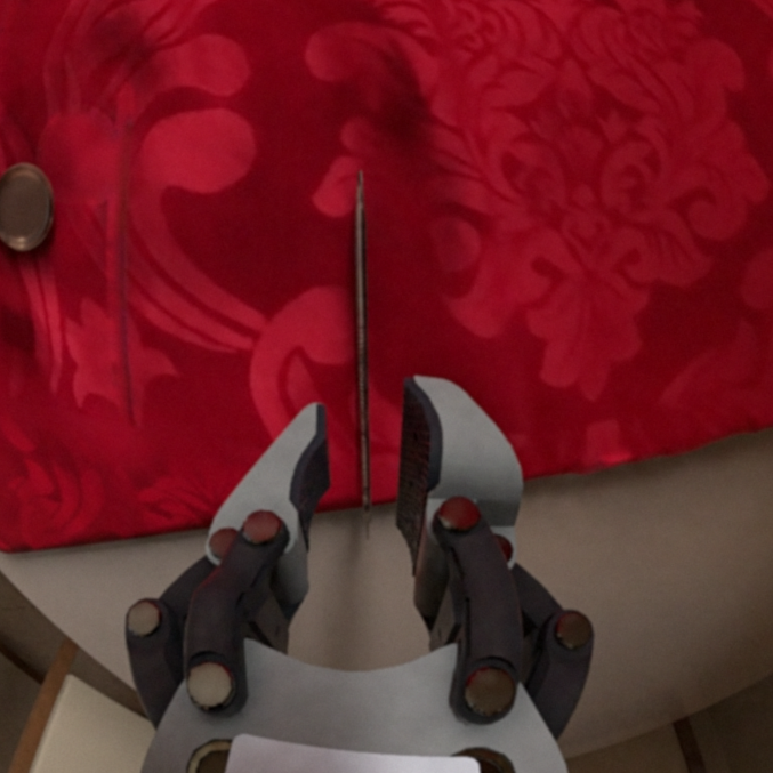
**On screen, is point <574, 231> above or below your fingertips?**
above

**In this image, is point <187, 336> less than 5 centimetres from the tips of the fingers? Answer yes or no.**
no

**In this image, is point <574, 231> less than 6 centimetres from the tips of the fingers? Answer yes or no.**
no

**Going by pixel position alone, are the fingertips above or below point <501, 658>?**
above

